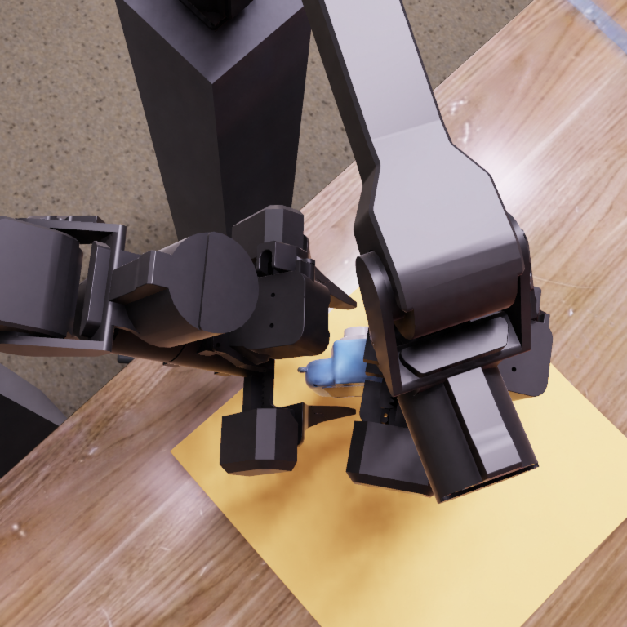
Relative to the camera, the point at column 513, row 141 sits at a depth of 82.4 centimeters.
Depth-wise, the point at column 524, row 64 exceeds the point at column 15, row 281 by 36.8 centimeters.
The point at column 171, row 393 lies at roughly 74.3 centimeters from the camera.
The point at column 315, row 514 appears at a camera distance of 72.4 centimeters.
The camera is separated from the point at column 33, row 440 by 126.5 centimeters.
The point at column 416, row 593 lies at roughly 71.3 centimeters from the camera.
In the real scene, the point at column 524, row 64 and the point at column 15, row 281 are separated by 57.1 centimeters, point to point.
